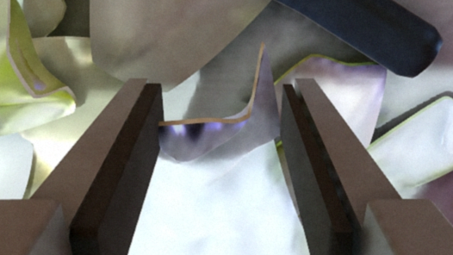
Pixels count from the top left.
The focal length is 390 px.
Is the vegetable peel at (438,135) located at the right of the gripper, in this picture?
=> yes
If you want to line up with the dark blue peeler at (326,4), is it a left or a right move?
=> right
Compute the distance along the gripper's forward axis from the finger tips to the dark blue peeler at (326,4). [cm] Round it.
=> 5 cm
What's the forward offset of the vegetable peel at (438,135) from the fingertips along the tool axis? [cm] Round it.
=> 5 cm
